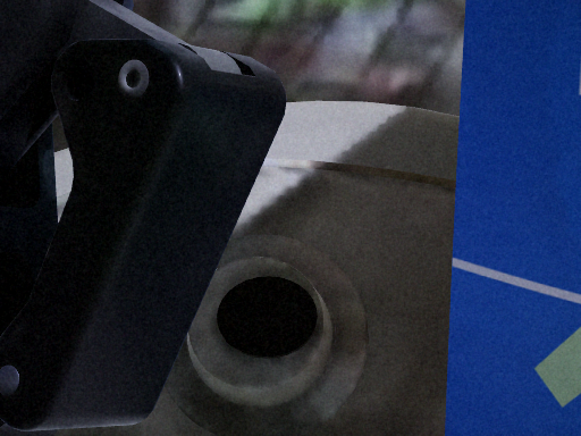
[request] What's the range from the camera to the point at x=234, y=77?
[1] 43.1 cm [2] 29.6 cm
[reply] [2] 29.6 cm
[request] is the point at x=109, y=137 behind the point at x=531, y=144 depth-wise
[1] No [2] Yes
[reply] [1] No
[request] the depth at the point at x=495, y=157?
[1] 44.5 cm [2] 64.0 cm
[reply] [1] 44.5 cm
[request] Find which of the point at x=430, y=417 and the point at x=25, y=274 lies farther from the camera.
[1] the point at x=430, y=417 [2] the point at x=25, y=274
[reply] [1] the point at x=430, y=417
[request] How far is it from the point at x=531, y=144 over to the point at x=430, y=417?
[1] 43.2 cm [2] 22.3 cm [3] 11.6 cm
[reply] [2] 22.3 cm
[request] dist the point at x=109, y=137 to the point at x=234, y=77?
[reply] 2.0 cm
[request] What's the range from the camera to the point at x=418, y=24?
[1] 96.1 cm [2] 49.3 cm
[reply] [1] 96.1 cm
